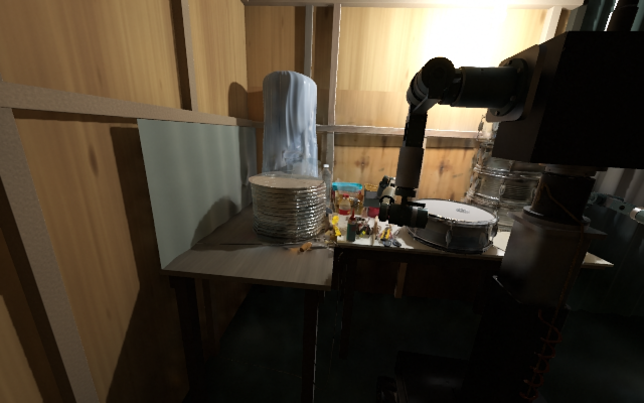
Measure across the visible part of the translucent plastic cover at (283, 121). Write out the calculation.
Actual size ≈ 30.9 cm
Edge pixels: (263, 121), (315, 121)
Size in pixels = 315 - 263 = 52 px
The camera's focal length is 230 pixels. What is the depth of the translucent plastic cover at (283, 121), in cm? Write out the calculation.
Distance = focal length · actual size / size in pixels = 230 · 30.9 / 52 = 136.7 cm
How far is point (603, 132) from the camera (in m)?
0.513
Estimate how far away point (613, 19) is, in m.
0.518
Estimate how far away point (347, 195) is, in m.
1.156
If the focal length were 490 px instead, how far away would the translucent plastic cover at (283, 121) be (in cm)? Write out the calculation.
Distance = focal length · actual size / size in pixels = 490 · 30.9 / 52 = 291.2 cm
